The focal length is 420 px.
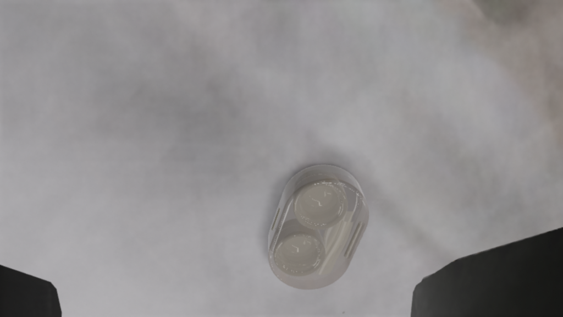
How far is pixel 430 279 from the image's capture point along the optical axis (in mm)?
76

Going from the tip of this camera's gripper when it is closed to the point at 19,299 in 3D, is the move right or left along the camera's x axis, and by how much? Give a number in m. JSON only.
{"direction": "left", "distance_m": 0.037}

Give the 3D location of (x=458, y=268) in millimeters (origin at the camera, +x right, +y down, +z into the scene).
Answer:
(27, 17, 63)

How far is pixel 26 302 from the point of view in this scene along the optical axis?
0.256ft

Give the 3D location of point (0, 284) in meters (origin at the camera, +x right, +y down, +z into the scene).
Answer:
(-0.048, 0.021, 0.071)

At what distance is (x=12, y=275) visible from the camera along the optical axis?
2.91 inches

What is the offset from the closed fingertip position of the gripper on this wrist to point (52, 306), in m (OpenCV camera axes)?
(-0.037, 0.007, 0.001)

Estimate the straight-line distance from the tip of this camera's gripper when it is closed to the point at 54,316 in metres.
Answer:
0.038

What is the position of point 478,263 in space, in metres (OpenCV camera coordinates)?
(0.027, 0.014, 0.057)

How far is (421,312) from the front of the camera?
0.268 feet

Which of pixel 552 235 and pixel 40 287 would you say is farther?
pixel 40 287

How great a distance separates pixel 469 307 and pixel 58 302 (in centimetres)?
8.0

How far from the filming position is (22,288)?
3.03 inches

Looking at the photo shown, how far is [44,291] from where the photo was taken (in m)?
0.084

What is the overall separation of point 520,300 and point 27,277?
81mm

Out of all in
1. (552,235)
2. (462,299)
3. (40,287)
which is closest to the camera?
(552,235)

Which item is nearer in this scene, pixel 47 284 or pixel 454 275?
pixel 454 275

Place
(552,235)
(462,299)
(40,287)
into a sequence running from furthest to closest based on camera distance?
(40,287)
(462,299)
(552,235)

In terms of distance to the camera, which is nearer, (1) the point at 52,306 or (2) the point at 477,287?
(2) the point at 477,287

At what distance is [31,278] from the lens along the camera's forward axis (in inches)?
3.13

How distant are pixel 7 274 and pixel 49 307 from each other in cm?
1.7

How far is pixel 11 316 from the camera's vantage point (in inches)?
2.91

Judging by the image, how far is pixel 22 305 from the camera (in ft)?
0.253
